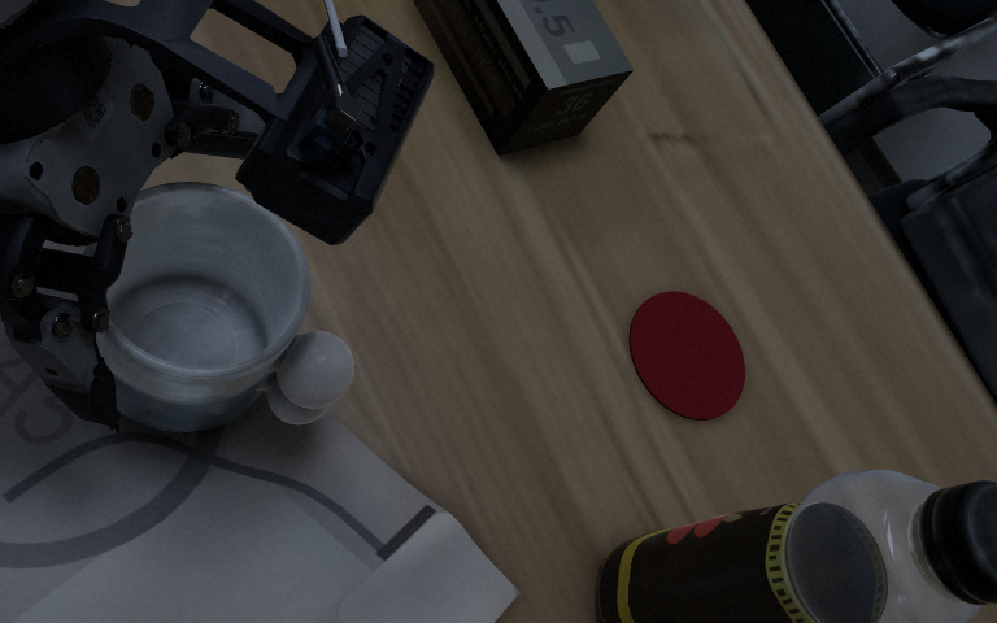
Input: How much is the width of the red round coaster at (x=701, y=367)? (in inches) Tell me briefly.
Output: 3.6 in or so.
